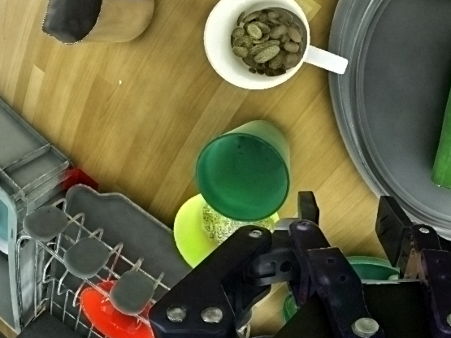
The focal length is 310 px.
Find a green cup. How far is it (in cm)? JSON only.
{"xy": [240, 180], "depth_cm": 30.2}
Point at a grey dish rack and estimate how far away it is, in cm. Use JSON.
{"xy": [38, 232], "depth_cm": 25.4}
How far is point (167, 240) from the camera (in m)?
0.37
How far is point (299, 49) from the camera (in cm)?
24.5
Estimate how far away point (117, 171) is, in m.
0.36
